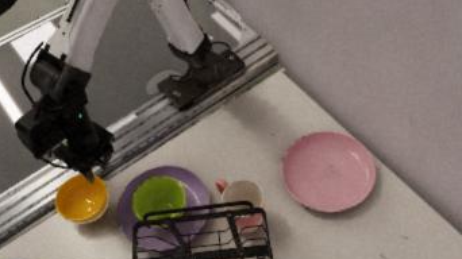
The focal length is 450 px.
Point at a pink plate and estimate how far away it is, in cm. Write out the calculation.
Position in the image: (343, 159)
Endpoints: (280, 171), (375, 171)
Apparent size = 375 - 280 = 95 px
Physical size ~ 20.0 cm
Distance from the camera = focal length * physical size / apparent size = 450 * 20.0 / 95 = 94.7 cm
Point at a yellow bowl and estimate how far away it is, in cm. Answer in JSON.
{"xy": [81, 193], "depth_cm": 100.9}
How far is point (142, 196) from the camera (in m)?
0.966
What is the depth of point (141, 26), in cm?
126.6
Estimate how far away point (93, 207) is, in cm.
100.0
